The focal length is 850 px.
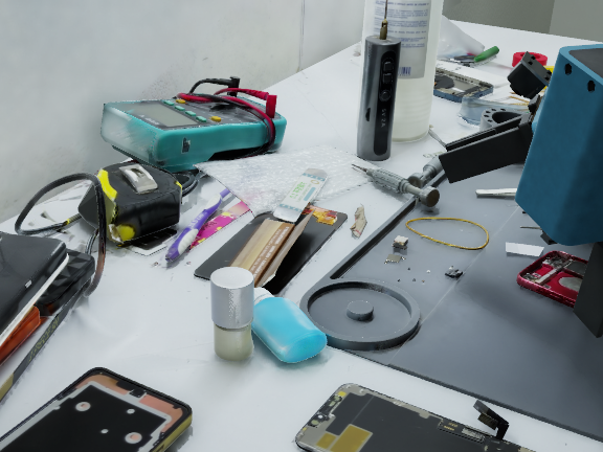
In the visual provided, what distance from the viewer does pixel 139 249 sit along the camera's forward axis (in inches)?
26.68

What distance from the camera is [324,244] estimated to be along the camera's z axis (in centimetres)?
70.1

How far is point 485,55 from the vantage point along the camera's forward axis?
48.33 inches

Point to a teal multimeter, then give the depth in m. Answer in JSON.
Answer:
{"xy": [209, 136], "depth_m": 0.788}

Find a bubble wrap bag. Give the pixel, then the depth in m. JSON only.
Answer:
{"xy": [271, 188], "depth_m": 0.764}

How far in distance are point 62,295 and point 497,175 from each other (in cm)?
46.2

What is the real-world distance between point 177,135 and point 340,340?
0.916ft

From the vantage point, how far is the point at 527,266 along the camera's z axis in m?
0.680

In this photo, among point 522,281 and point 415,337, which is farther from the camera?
point 522,281

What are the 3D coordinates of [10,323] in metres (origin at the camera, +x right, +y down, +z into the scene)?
(-0.183, 0.062, 0.531)

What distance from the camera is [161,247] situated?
0.682m

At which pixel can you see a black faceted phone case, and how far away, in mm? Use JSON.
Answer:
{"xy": [66, 287], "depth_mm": 585}

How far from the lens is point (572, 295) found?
63.7 cm

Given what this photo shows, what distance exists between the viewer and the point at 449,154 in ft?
2.095

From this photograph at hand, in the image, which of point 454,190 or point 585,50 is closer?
point 585,50

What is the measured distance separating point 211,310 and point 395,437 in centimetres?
14.0

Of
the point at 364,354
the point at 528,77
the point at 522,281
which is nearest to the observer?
the point at 364,354

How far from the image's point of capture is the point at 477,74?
1.155 metres

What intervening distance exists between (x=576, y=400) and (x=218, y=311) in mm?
229

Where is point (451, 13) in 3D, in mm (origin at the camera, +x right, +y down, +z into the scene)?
(311, -441, 1761)
